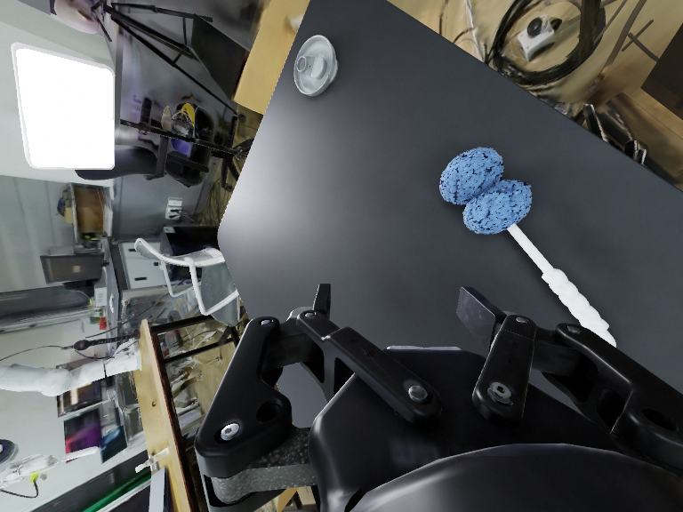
Comparing how far the brush located at (503, 206) and the flask lid located at (309, 75) are from the camera, the nearer is the brush.
The depth of the point at (620, 352) is 9.0 centimetres.
Seen from the camera, the point at (446, 293) lies at a depth of 30.3 centimetres.
In this image, the depth of the point at (268, 226) is roughly 55.8 centimetres.
